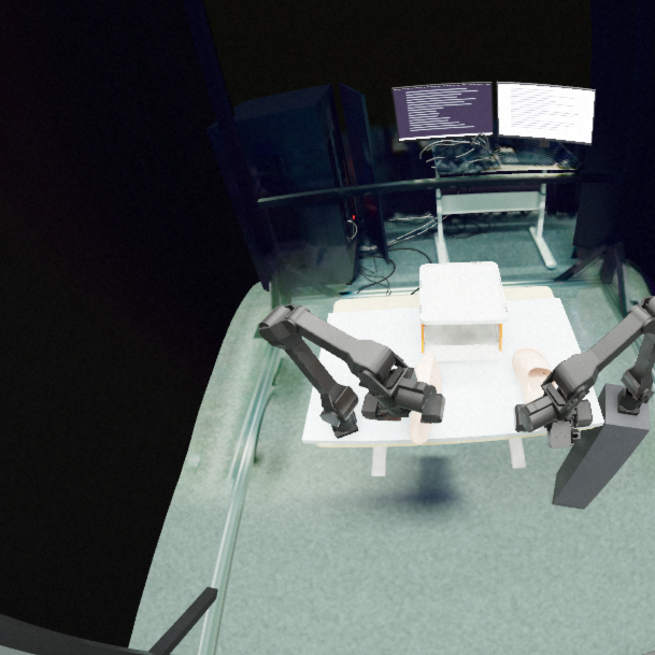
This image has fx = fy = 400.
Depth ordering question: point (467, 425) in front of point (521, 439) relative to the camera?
yes

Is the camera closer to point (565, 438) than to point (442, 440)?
yes

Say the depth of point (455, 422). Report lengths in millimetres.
It's roughly 991 millimetres from the lens.

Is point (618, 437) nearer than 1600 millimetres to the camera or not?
yes

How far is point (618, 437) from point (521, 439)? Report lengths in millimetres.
About 656 millimetres apart.

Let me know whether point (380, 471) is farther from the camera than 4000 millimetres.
no

